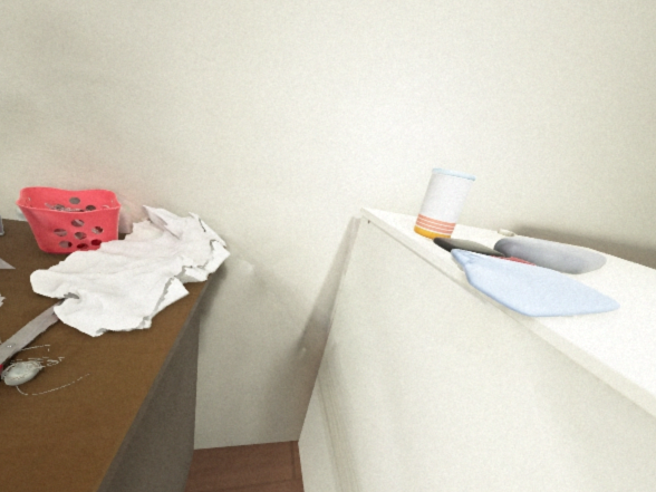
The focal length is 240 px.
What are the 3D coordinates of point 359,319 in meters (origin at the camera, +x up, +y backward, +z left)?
(-0.164, -0.540, -0.070)

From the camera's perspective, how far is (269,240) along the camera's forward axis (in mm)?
596

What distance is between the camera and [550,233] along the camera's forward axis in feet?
2.631

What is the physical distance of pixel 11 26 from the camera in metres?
0.377

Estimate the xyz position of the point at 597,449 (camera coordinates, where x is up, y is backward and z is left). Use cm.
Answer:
(-14.5, -17.6, -19.2)

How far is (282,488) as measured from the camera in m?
0.747

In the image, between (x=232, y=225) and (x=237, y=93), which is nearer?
(x=237, y=93)

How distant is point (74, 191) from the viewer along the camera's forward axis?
1.482ft

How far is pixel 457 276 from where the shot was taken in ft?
0.978

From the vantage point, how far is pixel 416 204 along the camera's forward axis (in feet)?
2.147

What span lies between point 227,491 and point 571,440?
3.034 ft

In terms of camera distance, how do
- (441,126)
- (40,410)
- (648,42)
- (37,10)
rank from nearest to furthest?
(40,410) < (37,10) < (441,126) < (648,42)

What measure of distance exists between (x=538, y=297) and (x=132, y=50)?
2.274ft

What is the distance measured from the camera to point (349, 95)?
1.723ft

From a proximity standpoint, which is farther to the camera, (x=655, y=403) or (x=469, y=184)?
(x=469, y=184)

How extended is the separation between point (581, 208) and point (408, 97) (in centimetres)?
70.3

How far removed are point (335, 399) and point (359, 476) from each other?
165 millimetres
